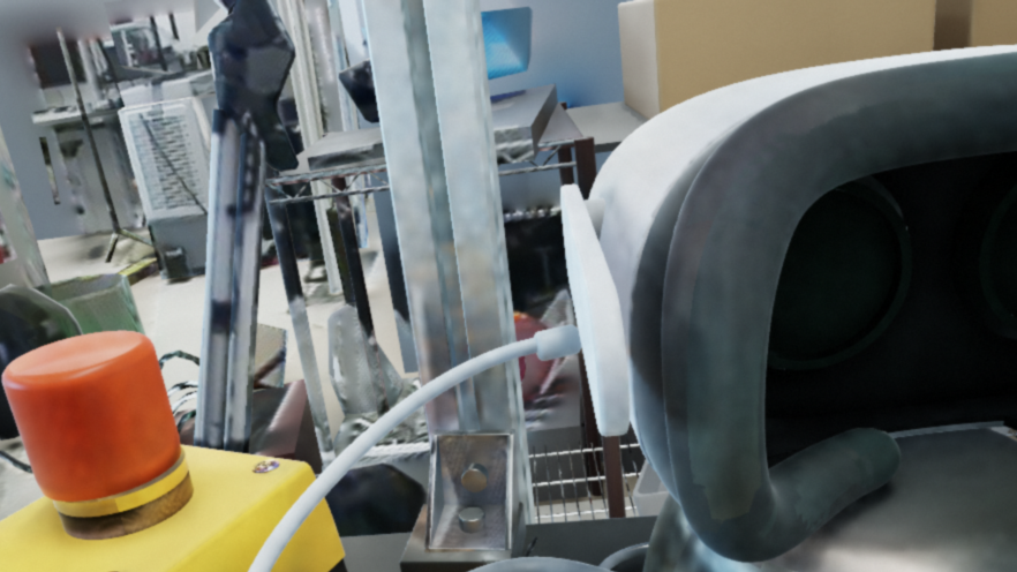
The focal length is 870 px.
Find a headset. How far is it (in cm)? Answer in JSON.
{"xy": [869, 211], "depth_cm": 20.8}
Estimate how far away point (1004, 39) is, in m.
1.029
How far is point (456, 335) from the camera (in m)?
0.295
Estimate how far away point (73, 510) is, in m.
0.219
